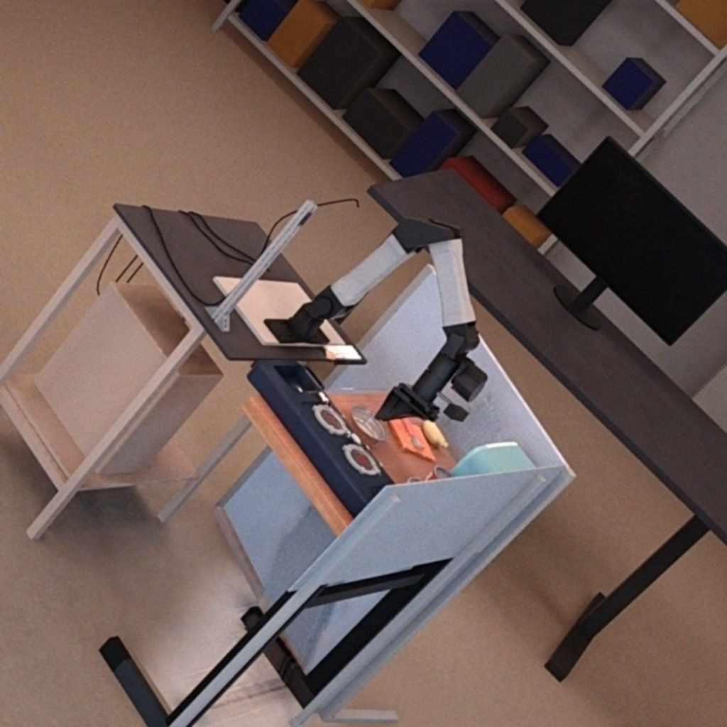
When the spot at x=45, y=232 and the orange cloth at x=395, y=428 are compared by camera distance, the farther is the spot at x=45, y=232.
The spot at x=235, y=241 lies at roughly 12.1 ft from the camera.
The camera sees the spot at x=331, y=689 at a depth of 11.9 ft.
